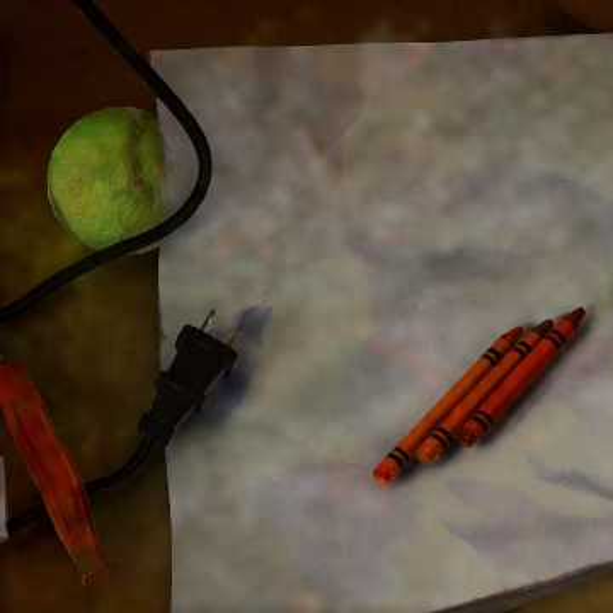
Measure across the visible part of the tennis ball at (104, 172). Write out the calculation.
Real size ≈ 5.6 cm
Edges: (95, 110), (116, 243)
Apparent size = √((116 - 95)² + (243 - 110)²) = 135 px
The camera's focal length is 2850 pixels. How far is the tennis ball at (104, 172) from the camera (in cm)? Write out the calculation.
Depth = focal length · real size / apparent size = 2850 · 5.6 / 135 = 118.2 cm
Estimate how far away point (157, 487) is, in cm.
111.5
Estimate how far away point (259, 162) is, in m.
1.179
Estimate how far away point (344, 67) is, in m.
1.189
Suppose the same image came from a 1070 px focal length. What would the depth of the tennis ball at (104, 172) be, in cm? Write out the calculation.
Depth = focal length · real size / apparent size = 1070 · 5.6 / 135 = 44.4 cm
